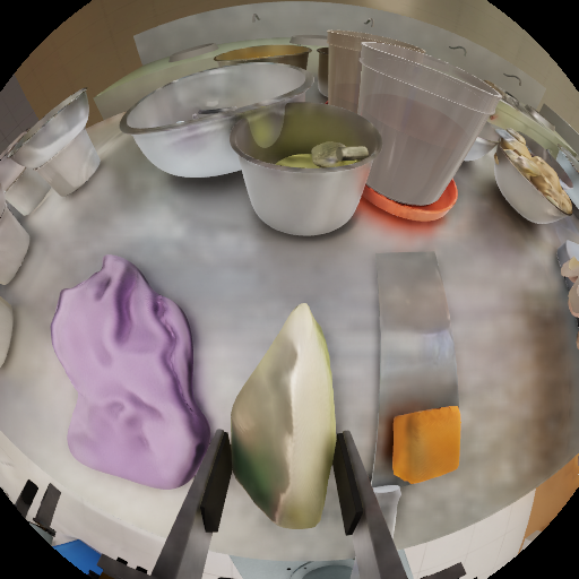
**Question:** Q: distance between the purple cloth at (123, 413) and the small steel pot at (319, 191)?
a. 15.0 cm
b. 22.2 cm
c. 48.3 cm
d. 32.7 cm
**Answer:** b. 22.2 cm

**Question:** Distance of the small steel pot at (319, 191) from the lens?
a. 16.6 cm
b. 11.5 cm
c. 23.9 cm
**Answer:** a. 16.6 cm

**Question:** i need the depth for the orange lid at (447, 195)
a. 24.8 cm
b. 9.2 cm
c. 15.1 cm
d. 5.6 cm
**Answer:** a. 24.8 cm

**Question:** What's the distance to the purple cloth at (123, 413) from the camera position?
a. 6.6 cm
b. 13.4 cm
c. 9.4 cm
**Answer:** b. 13.4 cm

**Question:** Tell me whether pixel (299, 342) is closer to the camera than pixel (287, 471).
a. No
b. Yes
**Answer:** a. No

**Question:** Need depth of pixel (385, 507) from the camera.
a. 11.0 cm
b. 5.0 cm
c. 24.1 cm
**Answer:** a. 11.0 cm

